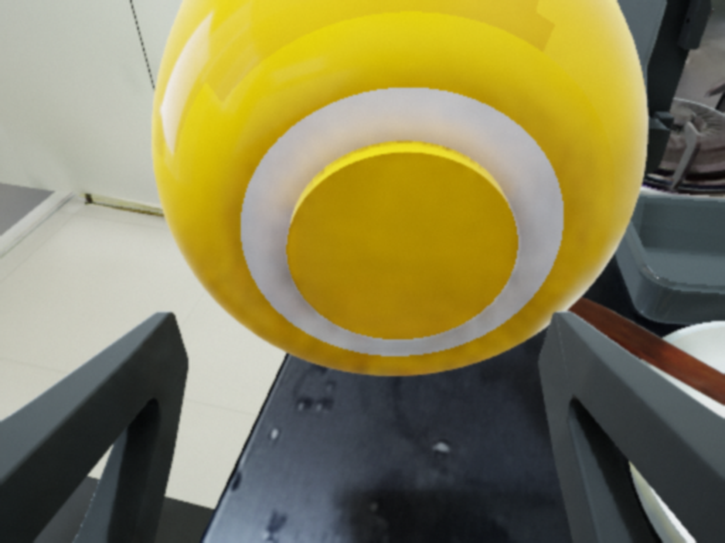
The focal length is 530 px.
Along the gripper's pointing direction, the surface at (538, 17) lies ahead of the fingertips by 0.032 m.
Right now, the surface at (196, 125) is 0.053 m from the gripper tips.
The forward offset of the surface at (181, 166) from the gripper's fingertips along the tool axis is 0.031 m.
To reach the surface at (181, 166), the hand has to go left.
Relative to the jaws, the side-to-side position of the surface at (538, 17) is 0.031 m right.
